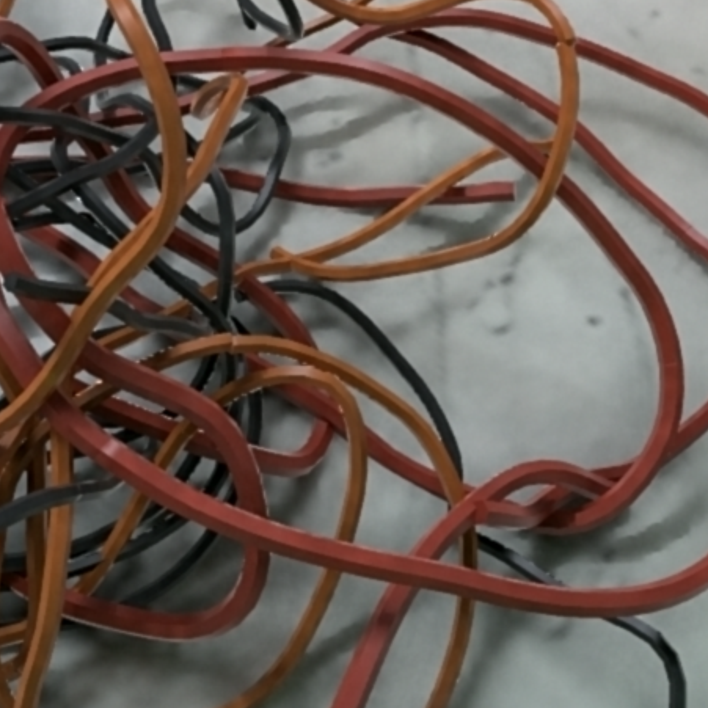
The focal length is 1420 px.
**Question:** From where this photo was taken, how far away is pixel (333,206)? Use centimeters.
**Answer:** around 21.3 centimeters

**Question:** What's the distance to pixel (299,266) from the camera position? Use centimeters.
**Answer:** around 20.0 centimeters

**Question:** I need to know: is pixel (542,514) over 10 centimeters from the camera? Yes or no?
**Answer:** yes

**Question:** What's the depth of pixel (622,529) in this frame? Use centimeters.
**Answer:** around 19.1 centimeters

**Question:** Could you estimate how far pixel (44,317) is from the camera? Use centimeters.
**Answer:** around 14.4 centimeters

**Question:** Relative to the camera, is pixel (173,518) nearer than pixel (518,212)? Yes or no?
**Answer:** yes

